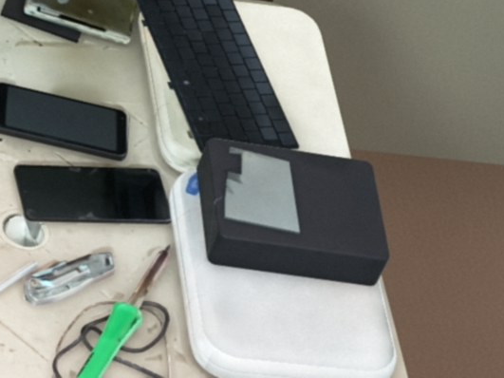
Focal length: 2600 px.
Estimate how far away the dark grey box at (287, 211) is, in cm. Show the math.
True span ≈ 19.3 cm
Endpoints: (200, 199), (384, 225)
Span in the image = √((384 - 200)² + (225 - 199)²) = 186 px
Depth = focal length · true span / span in the image = 2600 · 19.3 / 186 = 269.8 cm
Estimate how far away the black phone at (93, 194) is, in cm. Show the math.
True span ≈ 16.3 cm
Endpoints: (19, 193), (166, 196)
Span in the image = √((166 - 19)² + (196 - 193)²) = 147 px
Depth = focal length · true span / span in the image = 2600 · 16.3 / 147 = 288.3 cm
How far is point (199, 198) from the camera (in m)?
2.725
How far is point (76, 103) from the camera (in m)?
2.831
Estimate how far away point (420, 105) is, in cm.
391.5
